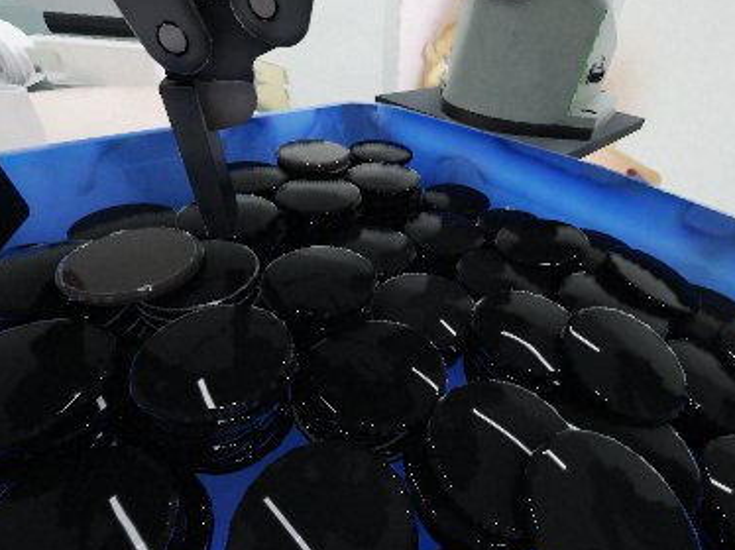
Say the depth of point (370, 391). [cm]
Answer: 8.6 cm
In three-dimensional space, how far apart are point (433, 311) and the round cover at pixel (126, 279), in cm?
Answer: 8.8 cm
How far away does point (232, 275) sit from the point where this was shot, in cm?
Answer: 11.5 cm
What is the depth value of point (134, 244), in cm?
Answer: 12.0 cm
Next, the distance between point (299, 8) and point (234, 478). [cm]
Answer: 10.9 cm
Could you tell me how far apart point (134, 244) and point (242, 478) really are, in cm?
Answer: 7.8 cm
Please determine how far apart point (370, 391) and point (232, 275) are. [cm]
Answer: 5.7 cm
